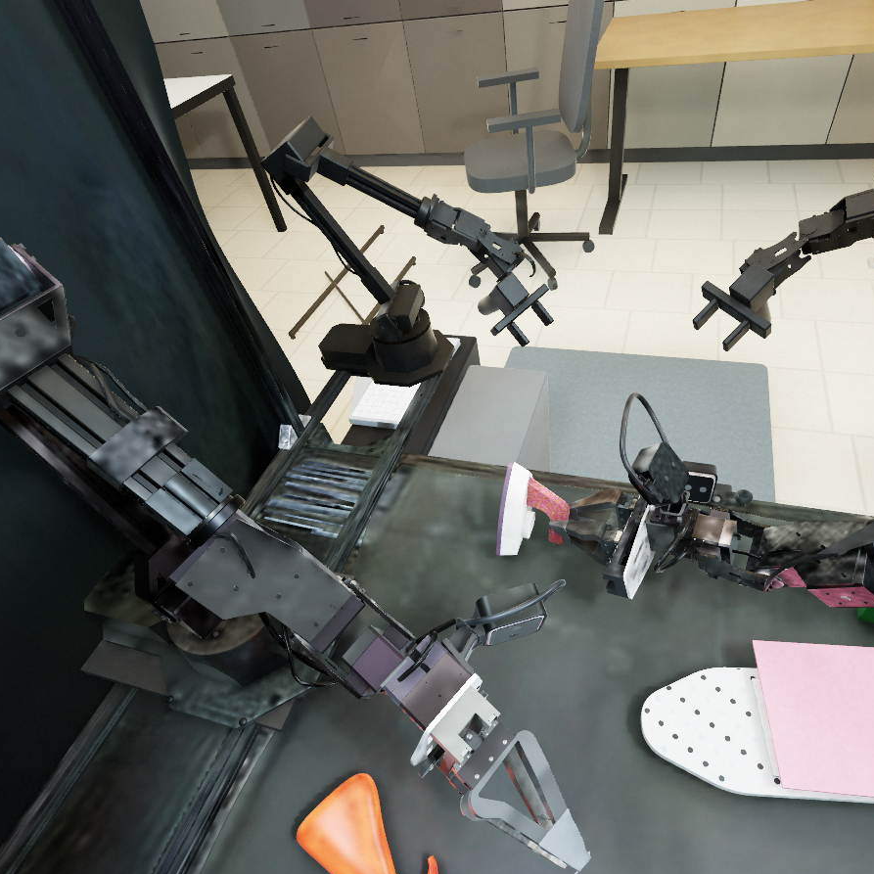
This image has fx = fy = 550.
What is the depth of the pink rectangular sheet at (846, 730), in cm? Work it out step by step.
Actual span ≈ 13.5 cm
Edges: (843, 794), (852, 646)
Span in pixels = √((852 − 843)² + (794 − 646)²) = 148 px
Distance from the camera = focal length × actual span ÷ span in pixels = 550 × 13.5 ÷ 148 = 50.2 cm
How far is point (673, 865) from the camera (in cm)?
47.5
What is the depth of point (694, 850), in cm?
48.0
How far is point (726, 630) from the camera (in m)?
0.603
